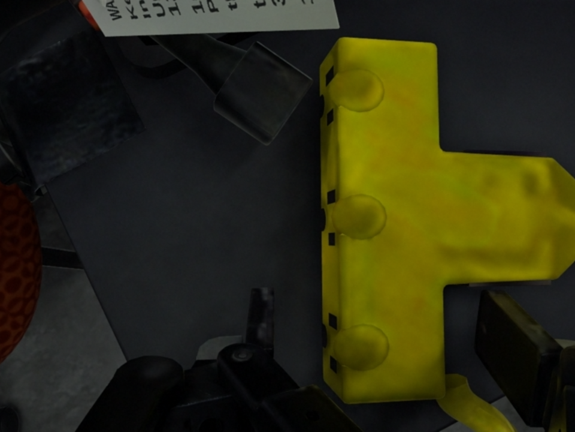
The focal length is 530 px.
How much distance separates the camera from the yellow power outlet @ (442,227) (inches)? About 6.3 in.
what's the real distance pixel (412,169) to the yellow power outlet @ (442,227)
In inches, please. About 0.8 in.
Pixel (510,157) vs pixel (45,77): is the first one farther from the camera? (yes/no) No.
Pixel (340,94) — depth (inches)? About 6.1 in.
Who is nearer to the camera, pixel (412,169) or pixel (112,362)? Pixel (412,169).
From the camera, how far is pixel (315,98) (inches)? About 7.8 in.
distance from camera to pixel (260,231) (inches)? About 7.5 in.
